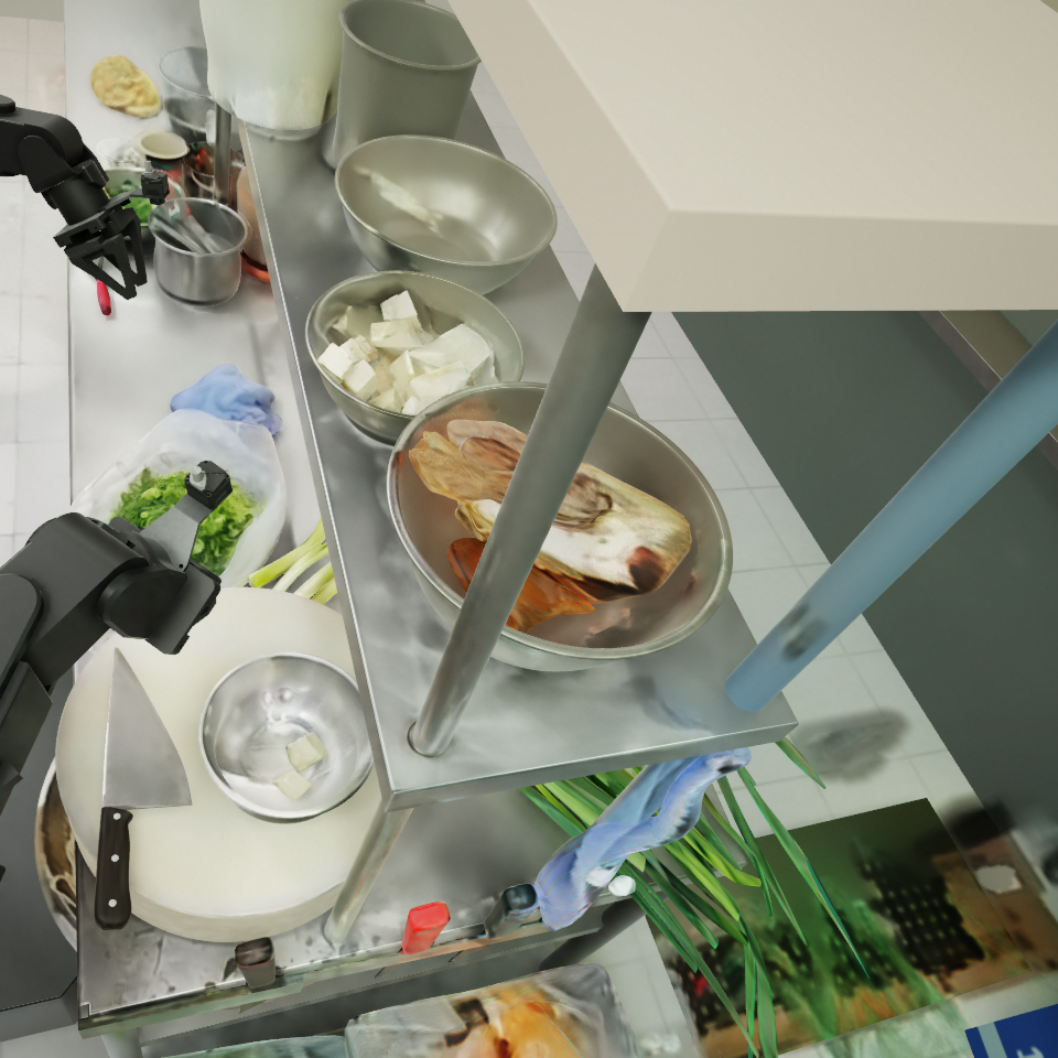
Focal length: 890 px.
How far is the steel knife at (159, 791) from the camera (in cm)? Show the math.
Physical size ≈ 8.2 cm
Opposite edges: (103, 788), (190, 794)
Size in the image = √((190 - 103)² + (794 - 788)²) = 87 px
Distance from the camera = focal length · physical size / size in the image = 890 · 8.2 / 87 = 83.9 cm
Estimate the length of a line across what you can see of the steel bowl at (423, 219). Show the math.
Physical size ≈ 21.0 cm
Opposite edges: (335, 186), (553, 236)
Size in the image = √((553 - 335)² + (236 - 186)²) = 224 px
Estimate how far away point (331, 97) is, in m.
1.00
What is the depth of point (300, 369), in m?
0.77
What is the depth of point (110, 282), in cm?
107.3
